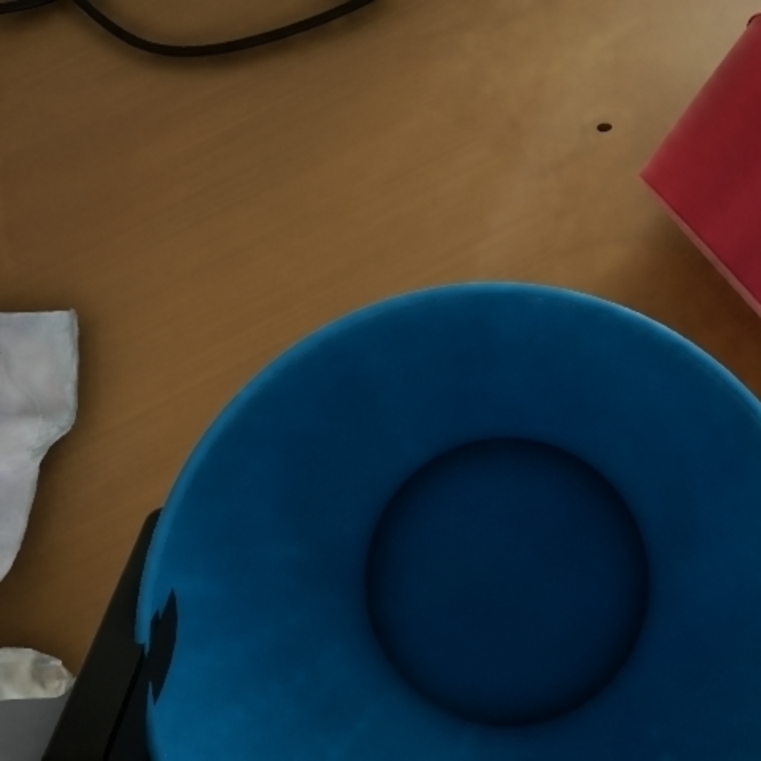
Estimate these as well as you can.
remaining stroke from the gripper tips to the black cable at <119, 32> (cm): 22
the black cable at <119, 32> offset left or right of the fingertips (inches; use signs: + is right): -5
